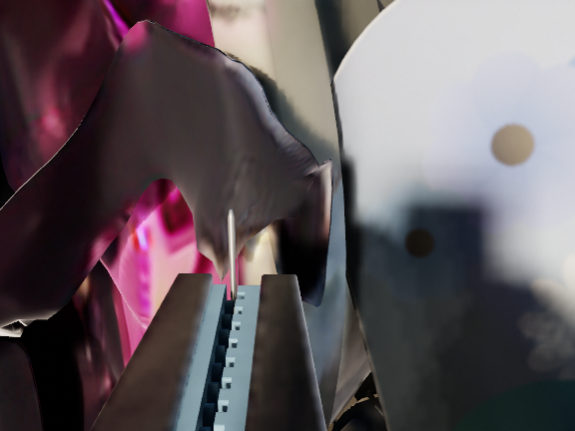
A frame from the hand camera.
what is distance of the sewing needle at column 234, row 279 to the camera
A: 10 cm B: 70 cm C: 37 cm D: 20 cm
A: 10 cm

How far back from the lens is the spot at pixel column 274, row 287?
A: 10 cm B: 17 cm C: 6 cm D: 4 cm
A: 10 cm

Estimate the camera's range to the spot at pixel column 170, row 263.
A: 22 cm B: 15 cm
A: 22 cm

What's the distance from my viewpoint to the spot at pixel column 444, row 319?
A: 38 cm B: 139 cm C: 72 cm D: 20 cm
D: 20 cm

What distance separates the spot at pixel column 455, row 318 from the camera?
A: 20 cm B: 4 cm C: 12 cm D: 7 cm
A: 20 cm

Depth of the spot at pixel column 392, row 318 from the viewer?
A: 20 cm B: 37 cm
A: 20 cm

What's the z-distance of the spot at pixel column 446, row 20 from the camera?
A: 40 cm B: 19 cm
B: 19 cm

